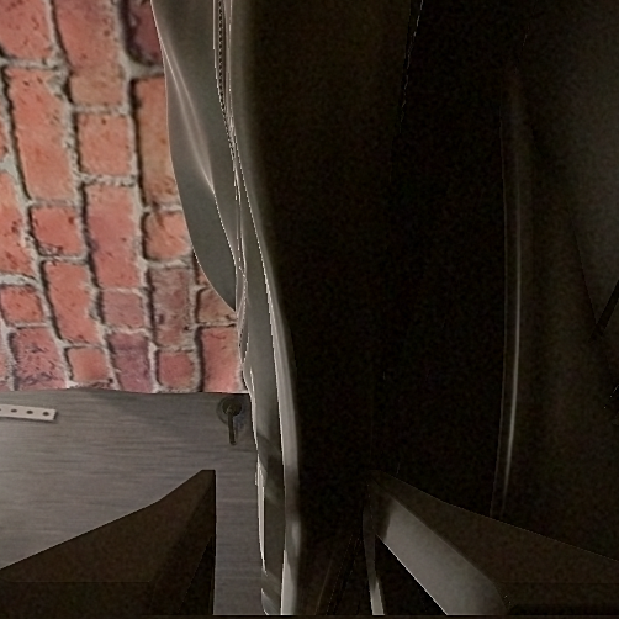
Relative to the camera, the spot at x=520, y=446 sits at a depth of 128 millimeters.
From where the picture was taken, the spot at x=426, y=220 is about 153 millimeters away.
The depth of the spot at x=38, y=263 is 1059 millimeters.
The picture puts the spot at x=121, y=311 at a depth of 1158 millimeters.
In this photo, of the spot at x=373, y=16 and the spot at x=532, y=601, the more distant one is the spot at x=373, y=16.
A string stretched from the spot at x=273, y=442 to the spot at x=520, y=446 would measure 46 millimeters.
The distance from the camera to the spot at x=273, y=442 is 152 millimeters.
